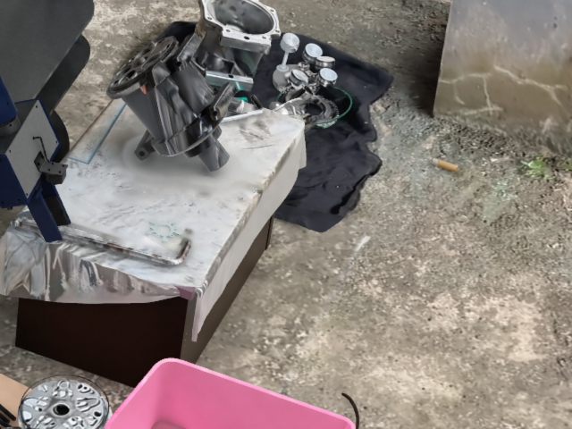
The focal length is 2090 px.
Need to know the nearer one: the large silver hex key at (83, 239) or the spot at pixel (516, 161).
the large silver hex key at (83, 239)
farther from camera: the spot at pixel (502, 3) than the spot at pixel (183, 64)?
yep
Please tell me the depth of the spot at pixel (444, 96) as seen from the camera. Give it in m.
about 3.85 metres
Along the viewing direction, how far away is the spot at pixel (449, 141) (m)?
about 3.82 metres
